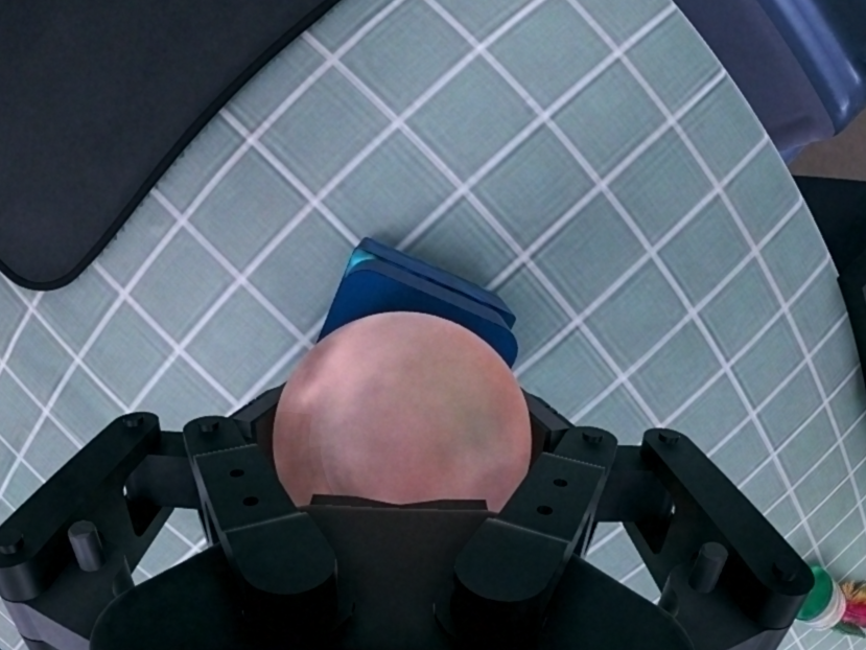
The lateral move that lines the hand up with the colourful toy seen at [837, 603] is 31.2cm right.
To line up on the colourful toy seen at [837, 603], the camera view shows the gripper should go down.
Ignoring sideways offset, the colourful toy seen at [837, 603] is ahead of the fingertips along the tool axis by 4.1cm.
